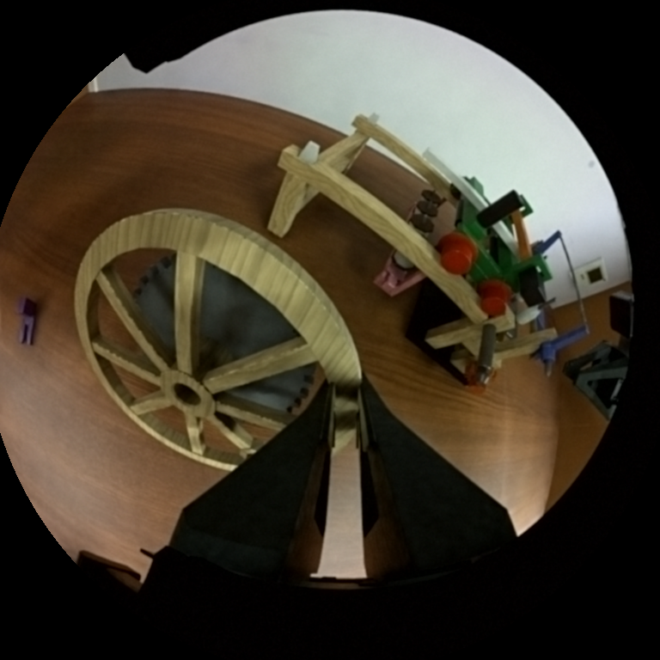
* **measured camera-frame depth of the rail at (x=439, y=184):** 0.227 m
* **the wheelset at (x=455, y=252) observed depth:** 0.149 m
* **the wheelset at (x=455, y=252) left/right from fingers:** 0.080 m right
